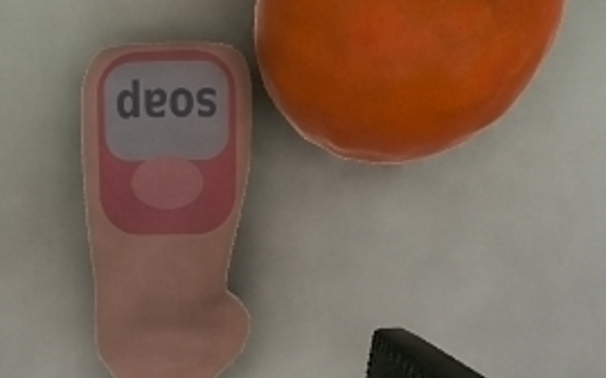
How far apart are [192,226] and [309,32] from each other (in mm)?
56

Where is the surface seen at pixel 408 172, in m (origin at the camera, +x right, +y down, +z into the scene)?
(0.030, -0.004, 0.199)

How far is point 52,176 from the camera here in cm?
17.2

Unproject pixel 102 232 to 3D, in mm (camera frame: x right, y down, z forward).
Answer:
(-56, 12, 148)

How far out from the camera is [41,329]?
0.170 metres

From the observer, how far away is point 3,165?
0.169 metres

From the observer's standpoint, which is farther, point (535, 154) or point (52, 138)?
point (535, 154)

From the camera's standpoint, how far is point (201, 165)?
0.494 feet

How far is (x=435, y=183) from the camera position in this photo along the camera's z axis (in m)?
0.201

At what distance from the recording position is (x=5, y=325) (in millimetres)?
167

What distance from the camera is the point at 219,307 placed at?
155 millimetres

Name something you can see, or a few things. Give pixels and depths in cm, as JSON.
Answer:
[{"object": "pink bottle", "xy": [172, 235], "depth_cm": 14.9}]

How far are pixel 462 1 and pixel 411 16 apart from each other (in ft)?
0.035

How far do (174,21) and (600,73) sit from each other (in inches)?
5.30

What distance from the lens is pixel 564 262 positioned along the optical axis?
0.687ft
